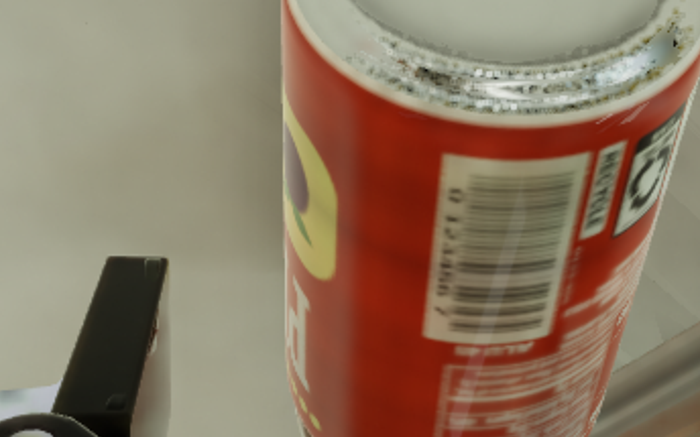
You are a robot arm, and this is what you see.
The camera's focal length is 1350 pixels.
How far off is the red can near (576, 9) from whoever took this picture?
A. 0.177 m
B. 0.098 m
A.
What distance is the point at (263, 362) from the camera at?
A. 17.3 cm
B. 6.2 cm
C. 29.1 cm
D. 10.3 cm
C.
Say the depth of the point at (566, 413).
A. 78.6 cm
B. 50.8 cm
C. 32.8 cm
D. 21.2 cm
D.
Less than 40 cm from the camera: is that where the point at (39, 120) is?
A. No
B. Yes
B.
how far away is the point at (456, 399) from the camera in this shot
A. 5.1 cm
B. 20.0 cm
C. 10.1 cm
B.
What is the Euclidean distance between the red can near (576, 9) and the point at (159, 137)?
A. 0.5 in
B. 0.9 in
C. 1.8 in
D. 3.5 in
D.
